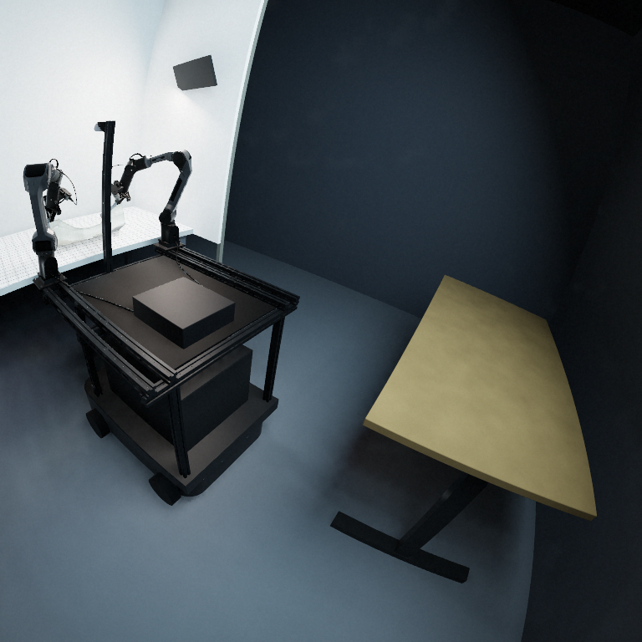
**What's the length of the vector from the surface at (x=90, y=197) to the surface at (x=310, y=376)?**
185 cm

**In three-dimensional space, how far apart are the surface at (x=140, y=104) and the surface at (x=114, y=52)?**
43 cm

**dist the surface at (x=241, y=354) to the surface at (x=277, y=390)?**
69 cm

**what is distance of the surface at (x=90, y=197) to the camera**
165 cm

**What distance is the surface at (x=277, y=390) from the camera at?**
186 cm

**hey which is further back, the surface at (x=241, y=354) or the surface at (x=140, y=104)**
The surface at (x=140, y=104)

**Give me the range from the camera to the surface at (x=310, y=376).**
203 cm

